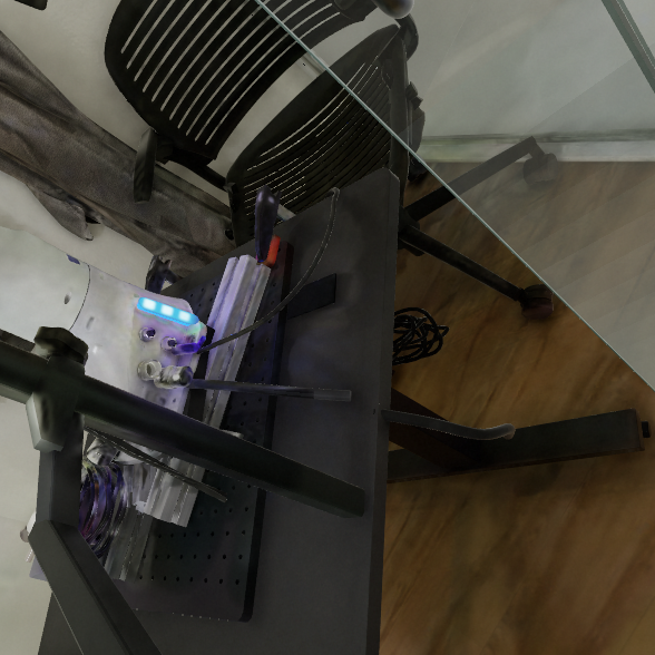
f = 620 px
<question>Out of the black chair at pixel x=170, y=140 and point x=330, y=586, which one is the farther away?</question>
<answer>The black chair at pixel x=170, y=140.</answer>
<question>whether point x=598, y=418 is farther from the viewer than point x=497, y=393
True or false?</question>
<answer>False.</answer>
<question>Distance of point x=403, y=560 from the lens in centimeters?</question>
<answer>136 cm.</answer>
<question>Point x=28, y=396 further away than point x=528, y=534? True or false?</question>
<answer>False.</answer>
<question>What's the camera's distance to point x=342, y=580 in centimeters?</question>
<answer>54 cm.</answer>
